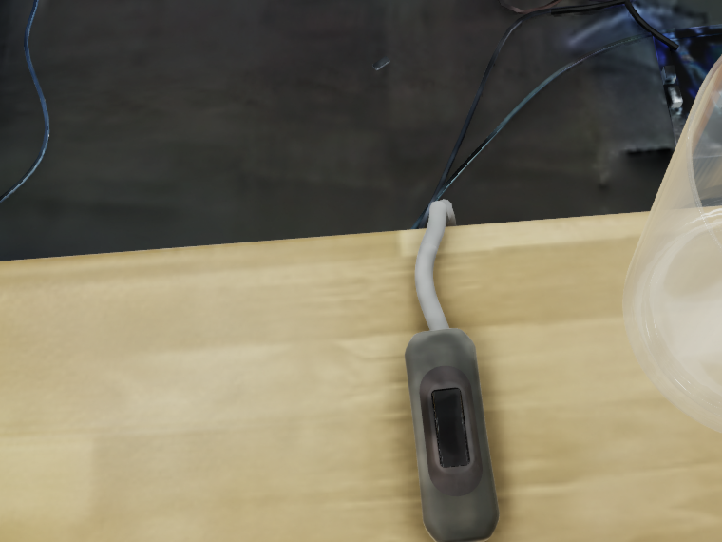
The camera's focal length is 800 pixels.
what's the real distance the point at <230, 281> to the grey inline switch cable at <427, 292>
0.069 meters
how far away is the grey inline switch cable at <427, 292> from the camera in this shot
0.257 meters
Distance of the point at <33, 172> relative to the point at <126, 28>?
0.278 meters
